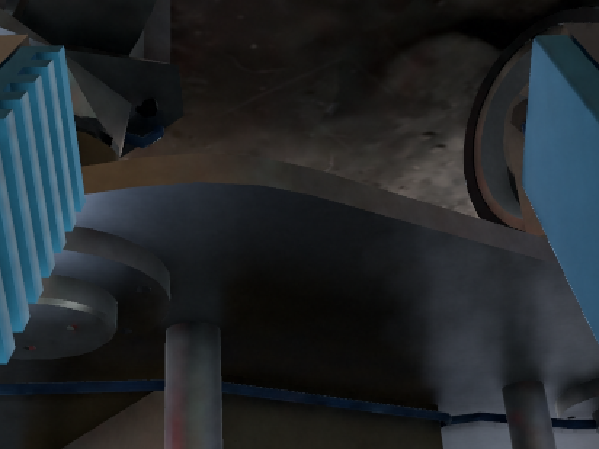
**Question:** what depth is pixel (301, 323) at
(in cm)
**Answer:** 38.3 centimeters

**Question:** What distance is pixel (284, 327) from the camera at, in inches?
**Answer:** 15.2 inches

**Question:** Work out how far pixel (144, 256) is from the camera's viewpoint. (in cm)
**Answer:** 31.1 centimeters

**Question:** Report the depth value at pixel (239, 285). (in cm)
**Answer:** 34.5 centimeters

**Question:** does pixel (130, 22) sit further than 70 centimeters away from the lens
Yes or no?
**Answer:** No

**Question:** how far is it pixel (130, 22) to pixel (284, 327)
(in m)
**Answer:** 0.138 meters

